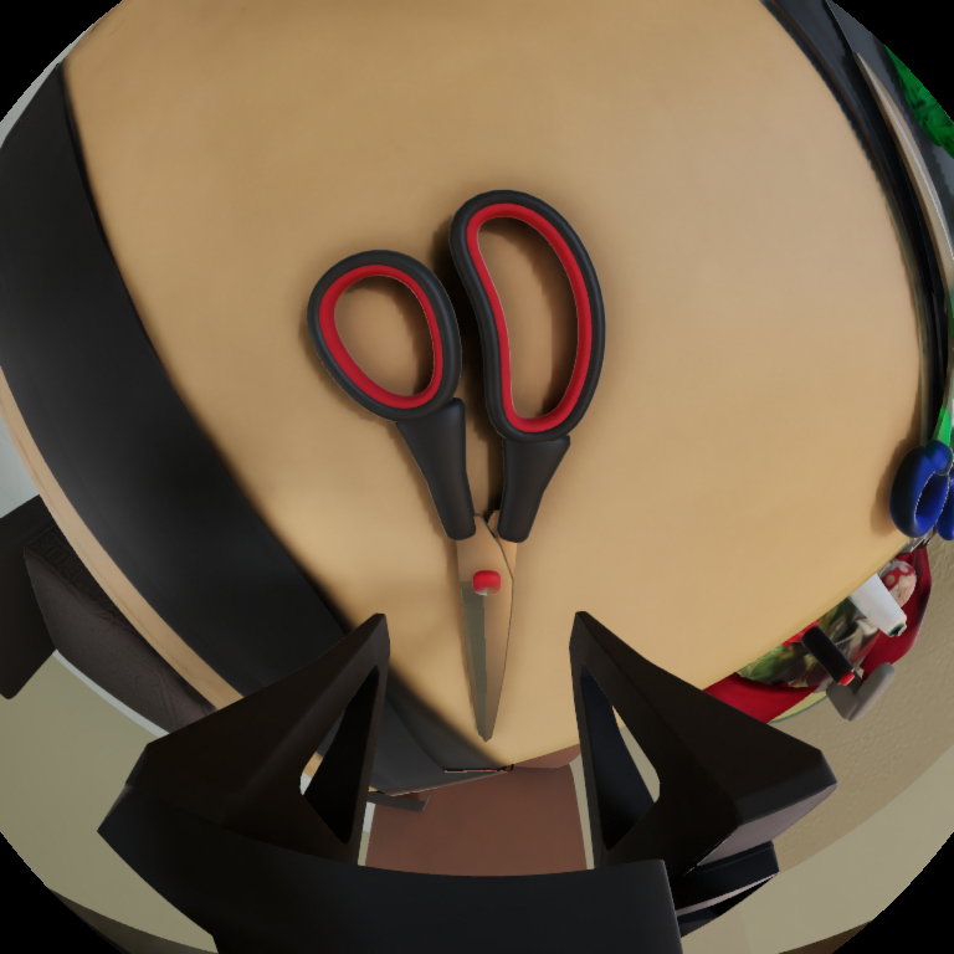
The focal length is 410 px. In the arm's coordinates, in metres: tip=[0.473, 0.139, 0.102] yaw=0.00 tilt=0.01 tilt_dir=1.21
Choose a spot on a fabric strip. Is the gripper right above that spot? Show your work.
Fabric strip: pixel (91, 390)
Spot straight below the gripper: (480, 568)
Gap right in the picture ≈ -0.165 m
Gap up in the picture ≈ 0.069 m
Picture right, in the arm's axes = (cos(yaw), sin(yaw)) = (cos(0.00), sin(0.00)) = (1.000, 0.000)
Picture up, in the arm's axes = (-sin(yaw), cos(yaw)) = (0.000, 1.000)
Move = gap right * picture right + gap up * picture up = -0.165 * (1.000, 0.000) + 0.069 * (0.000, 1.000) = (-0.165, 0.069) m
Target = tip + move = (0.473, 0.139) + (-0.165, 0.069) = (0.308, 0.208) m
Length of the move = sqrt((-0.165)^2 + 0.069^2) = 0.179 m
Lined up (within 0.02 m)? 0.179 >= 0.02, so no
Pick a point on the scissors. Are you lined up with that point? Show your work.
Scissors: pixel (547, 442)
Spot straight below the gripper: (480, 568)
Gap right in the picture ≈ 0.019 m
Gap up in the picture ≈ 0.046 m
Picture right, in the arm's axes = (cos(yaw), sin(yaw)) = (cos(0.00), sin(0.00)) = (1.000, 0.000)
Picture up, in the arm's axes = (-sin(yaw), cos(yaw)) = (0.000, 1.000)
Move = gap right * picture right + gap up * picture up = 0.019 * (1.000, 0.000) + 0.046 * (0.000, 1.000) = (0.019, 0.046) m
Target = tip + move = (0.473, 0.139) + (0.019, 0.046) = (0.492, 0.185) m
Length of the move = sqrt(0.019^2 + 0.046^2) = 0.050 m
Lined up (within 0.02 m)? 0.050 >= 0.02, so no
